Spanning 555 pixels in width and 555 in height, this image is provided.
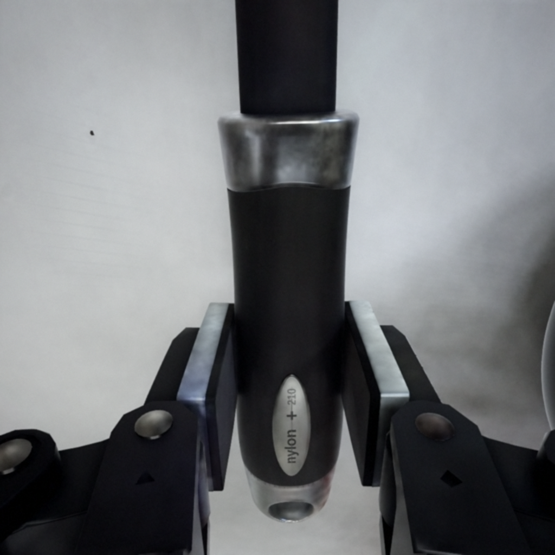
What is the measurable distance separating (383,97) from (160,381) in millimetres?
122

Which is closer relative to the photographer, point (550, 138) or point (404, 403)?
point (404, 403)

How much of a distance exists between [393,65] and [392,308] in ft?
0.327

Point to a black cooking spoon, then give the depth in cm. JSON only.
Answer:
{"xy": [302, 313], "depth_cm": 8.1}

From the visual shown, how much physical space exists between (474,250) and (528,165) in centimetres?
3.8

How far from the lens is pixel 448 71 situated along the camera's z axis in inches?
5.51

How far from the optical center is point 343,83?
0.465ft

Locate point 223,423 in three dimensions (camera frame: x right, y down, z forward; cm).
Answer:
(-1.0, 2.7, 7.7)

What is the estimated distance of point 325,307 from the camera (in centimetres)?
8.2

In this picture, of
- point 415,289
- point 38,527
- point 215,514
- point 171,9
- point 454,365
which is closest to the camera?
point 38,527

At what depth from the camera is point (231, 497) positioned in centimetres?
25.6

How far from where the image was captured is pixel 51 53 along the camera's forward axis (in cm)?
13.8

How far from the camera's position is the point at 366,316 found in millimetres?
90

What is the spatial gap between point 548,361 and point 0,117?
0.757ft

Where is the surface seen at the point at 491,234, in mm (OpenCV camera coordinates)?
(89, -18, 169)

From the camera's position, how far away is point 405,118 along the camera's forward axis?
147mm

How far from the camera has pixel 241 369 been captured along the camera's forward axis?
0.094 meters

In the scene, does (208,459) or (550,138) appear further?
(550,138)
